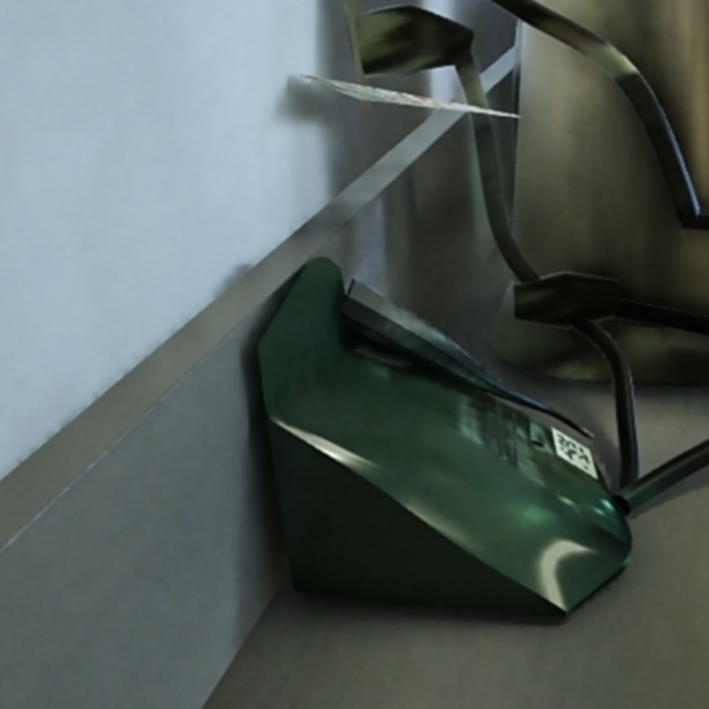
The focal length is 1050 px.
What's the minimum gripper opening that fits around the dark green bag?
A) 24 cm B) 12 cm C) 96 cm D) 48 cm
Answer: B)
